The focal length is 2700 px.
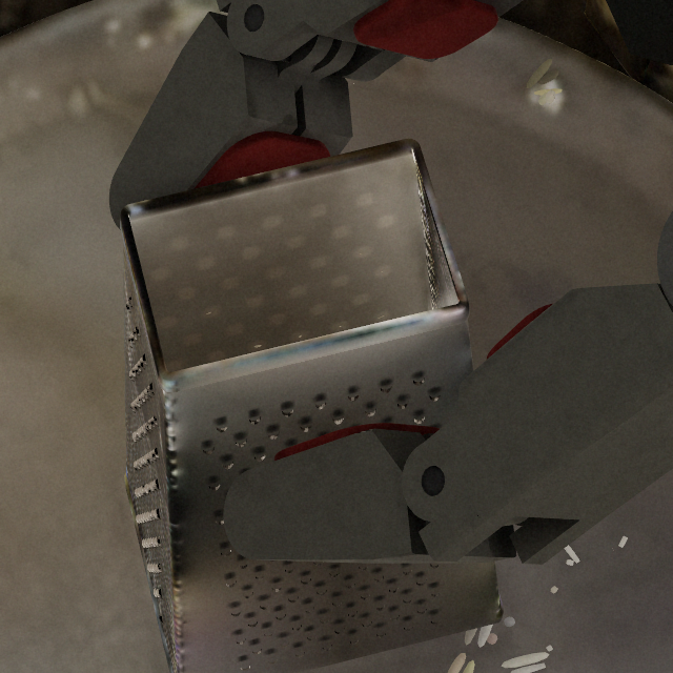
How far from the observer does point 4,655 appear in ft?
2.323

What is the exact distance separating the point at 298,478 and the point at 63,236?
0.738 ft

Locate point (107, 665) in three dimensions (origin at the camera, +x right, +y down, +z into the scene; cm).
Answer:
(-6.0, 8.6, 70.8)

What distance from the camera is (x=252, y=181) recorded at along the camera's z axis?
0.567 meters

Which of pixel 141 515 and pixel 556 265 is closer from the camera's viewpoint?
pixel 141 515

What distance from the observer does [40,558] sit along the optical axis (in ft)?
2.362

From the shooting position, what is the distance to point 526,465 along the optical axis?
51.5 cm

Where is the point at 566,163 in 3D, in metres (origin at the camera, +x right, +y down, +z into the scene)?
(0.066, -0.050, 0.776)

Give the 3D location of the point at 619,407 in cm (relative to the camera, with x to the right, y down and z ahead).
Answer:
(5.3, 1.3, 50.2)

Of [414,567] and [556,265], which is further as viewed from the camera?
[556,265]

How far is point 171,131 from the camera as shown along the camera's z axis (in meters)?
0.588

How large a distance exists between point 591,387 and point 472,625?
0.693 feet

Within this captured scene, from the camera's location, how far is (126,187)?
1.957 ft

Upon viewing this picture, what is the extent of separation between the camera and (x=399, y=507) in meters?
0.537

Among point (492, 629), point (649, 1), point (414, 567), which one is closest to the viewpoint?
point (649, 1)

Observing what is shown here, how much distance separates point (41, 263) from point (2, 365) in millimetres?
33

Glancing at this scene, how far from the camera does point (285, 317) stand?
0.647 metres

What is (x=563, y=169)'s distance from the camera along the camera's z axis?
0.775 metres

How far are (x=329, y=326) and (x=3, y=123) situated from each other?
157 mm

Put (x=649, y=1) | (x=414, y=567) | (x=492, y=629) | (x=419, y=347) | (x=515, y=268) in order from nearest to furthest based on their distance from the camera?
(x=649, y=1) < (x=419, y=347) < (x=414, y=567) < (x=492, y=629) < (x=515, y=268)

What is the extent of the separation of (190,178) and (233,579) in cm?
11.1

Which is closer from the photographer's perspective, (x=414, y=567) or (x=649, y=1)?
(x=649, y=1)

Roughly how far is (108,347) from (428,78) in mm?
124
